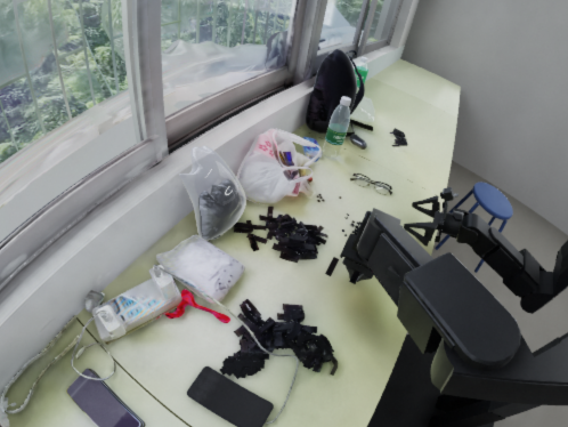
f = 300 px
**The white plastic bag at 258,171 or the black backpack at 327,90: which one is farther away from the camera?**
black backpack

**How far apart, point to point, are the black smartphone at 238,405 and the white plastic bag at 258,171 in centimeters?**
57.5

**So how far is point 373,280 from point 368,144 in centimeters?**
63.4

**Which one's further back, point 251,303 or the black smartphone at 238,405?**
point 251,303

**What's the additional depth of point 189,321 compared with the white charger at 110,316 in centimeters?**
10.9

